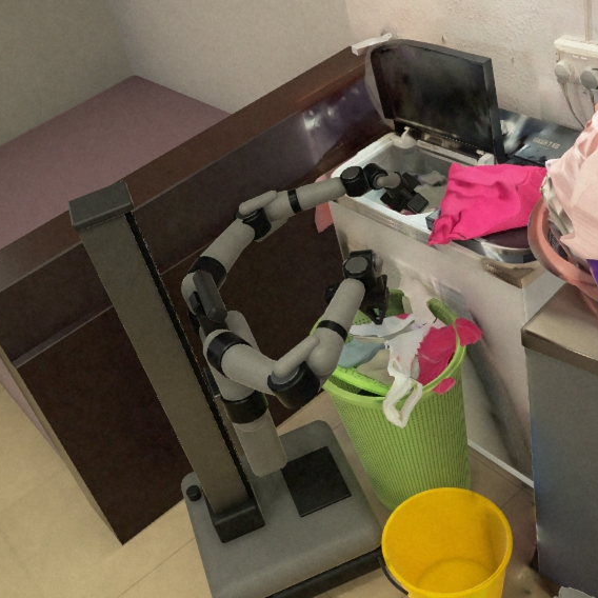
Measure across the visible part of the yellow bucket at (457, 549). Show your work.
True span: about 31.1 cm
Edges: (382, 542), (512, 542)
Apparent span = 512 - 382 = 130 px
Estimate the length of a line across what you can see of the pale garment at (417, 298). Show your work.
True span: about 13.5 cm
Edges: (411, 276), (424, 324)
Apparent span = sqrt((424 - 411)^2 + (324 - 276)^2) = 50 px
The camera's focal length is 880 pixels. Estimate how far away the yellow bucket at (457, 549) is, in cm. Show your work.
Distance from the camera = focal length * true span / apparent span = 880 * 31.1 / 130 = 210.5 cm
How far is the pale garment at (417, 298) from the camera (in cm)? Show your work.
Distance from the camera = focal length * true span / apparent span = 880 * 13.5 / 50 = 237.6 cm
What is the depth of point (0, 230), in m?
3.340
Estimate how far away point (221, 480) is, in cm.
224.8
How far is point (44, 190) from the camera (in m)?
3.511
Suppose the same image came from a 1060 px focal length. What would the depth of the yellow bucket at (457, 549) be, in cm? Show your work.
Distance from the camera = focal length * true span / apparent span = 1060 * 31.1 / 130 = 253.6 cm
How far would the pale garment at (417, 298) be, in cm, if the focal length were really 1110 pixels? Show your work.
Distance from the camera = focal length * true span / apparent span = 1110 * 13.5 / 50 = 299.7 cm
